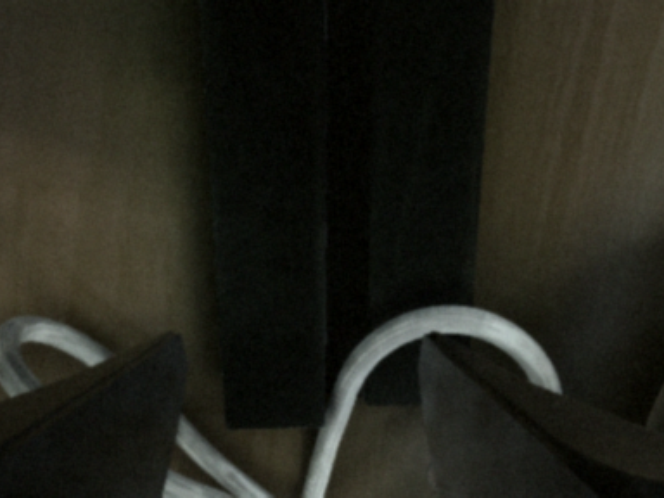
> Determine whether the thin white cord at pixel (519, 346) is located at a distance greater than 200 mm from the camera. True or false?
False.
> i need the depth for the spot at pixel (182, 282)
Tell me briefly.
Close to 171 mm.
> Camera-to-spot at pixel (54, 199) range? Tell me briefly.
The camera is 162 mm from the spot at pixel (54, 199).
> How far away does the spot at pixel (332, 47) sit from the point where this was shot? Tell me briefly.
152 mm, roughly.
